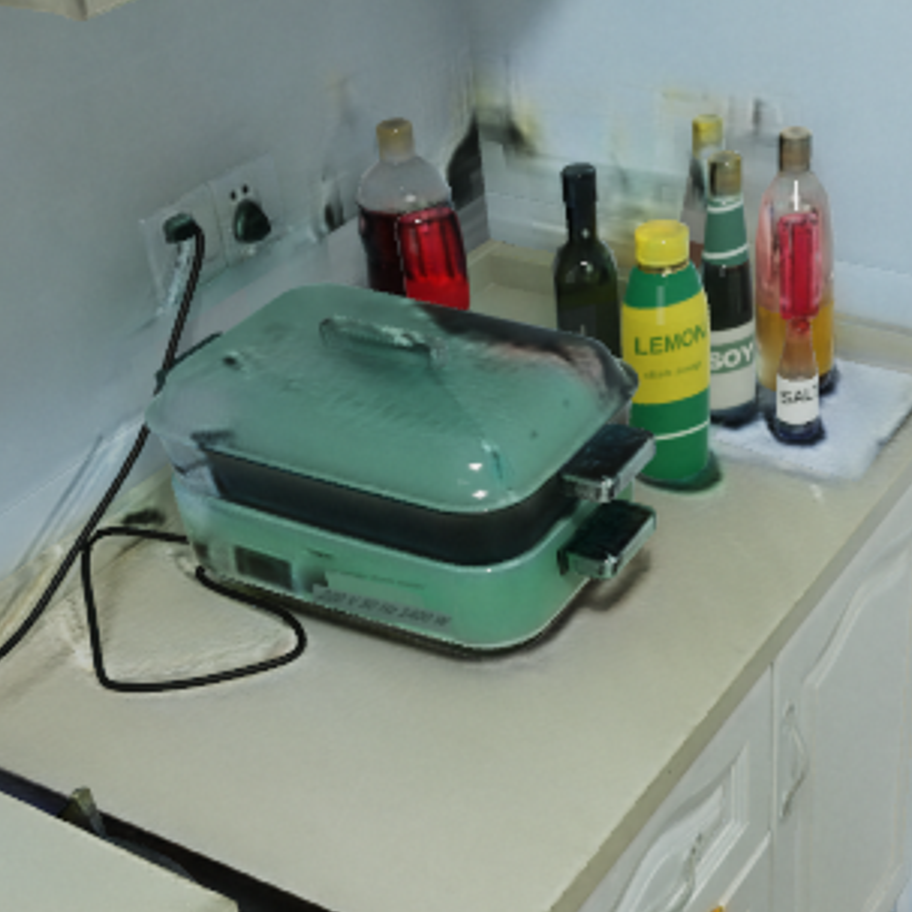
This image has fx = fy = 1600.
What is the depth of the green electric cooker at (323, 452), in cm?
134.6
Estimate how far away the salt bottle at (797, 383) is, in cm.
161.3
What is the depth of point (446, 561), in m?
1.27
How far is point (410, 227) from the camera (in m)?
1.48
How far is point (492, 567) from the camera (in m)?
1.26
